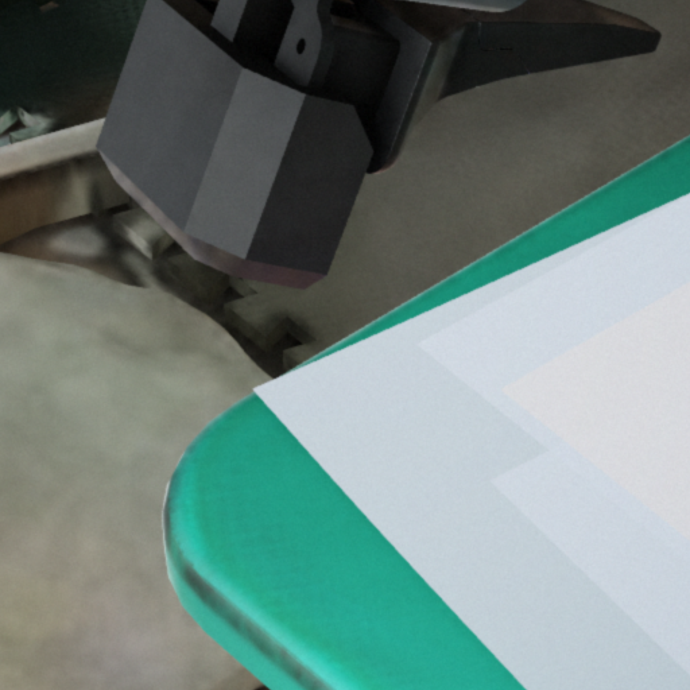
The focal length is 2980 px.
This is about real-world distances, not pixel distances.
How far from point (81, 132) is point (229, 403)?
0.778 feet

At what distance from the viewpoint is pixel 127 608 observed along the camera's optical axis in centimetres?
148.6

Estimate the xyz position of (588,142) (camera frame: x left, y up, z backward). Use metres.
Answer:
(-0.146, 0.122, -1.791)

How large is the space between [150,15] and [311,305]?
3.631 ft

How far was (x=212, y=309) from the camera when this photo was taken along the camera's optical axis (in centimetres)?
171.4

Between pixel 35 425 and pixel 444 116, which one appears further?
pixel 444 116

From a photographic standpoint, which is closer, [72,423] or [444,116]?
[72,423]

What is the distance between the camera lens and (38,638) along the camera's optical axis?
1.47m

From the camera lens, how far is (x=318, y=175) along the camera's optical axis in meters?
0.55

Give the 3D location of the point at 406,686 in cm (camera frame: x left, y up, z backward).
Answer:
(-1.0, -5.3, -46.2)

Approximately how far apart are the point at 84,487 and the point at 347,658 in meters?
1.08

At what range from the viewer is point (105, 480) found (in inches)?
60.98

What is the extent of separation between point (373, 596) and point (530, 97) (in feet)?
4.48

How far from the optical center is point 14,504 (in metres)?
1.53

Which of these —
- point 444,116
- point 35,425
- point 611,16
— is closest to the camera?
point 611,16

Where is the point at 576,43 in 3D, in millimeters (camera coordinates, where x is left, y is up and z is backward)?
(-46, 60, -590)

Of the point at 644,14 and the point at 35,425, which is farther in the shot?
the point at 644,14

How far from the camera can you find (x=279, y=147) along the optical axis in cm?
54.5

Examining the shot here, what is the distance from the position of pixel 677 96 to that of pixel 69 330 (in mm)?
431

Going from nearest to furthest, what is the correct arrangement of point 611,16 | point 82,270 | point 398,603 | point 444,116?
point 398,603 < point 611,16 < point 82,270 < point 444,116

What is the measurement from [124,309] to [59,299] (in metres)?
0.04

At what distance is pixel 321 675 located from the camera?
0.47 metres

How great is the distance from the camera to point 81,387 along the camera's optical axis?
1.60 m
